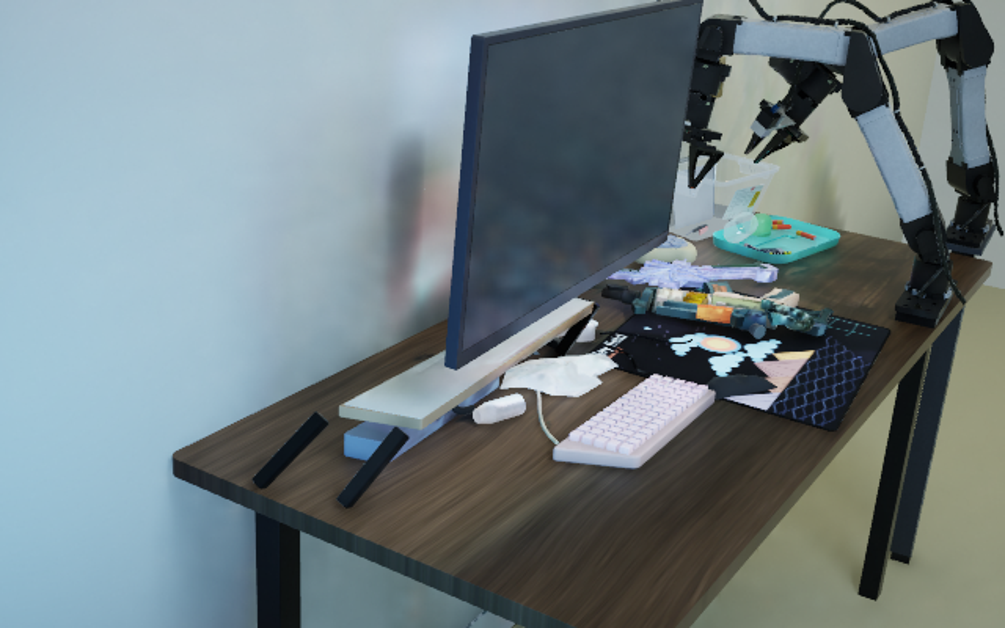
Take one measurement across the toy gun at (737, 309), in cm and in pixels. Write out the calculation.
Physical size ≈ 35.8 cm
Endpoints: (601, 296), (829, 318)
Apparent size = √((829 − 601)² + (318 − 296)²) = 229 px
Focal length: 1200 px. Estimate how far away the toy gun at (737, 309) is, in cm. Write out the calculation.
Distance from the camera = focal length × physical size ÷ apparent size = 1200 × 35.8 ÷ 229 = 187.6 cm
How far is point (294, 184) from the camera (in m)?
1.489
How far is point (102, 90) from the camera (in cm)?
120.4
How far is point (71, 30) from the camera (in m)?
1.155
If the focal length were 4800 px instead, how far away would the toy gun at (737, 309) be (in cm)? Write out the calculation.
Distance from the camera = focal length × physical size ÷ apparent size = 4800 × 35.8 ÷ 229 = 750.4 cm
